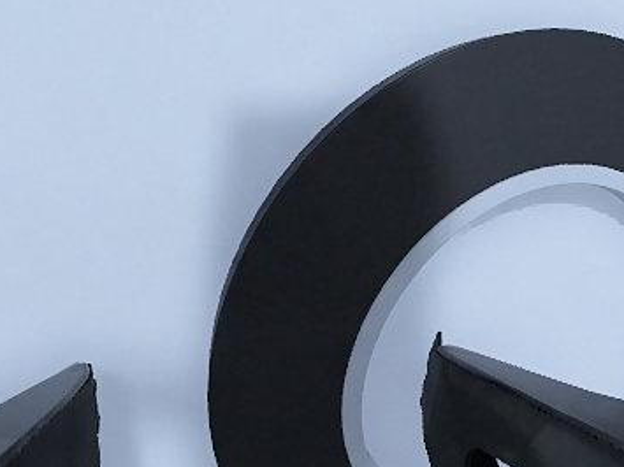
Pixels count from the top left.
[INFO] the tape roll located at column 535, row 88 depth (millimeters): 89
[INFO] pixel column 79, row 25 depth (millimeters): 84
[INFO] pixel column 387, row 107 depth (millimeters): 86
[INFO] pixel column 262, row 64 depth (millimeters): 90
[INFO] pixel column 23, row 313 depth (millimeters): 94
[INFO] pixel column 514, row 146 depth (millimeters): 91
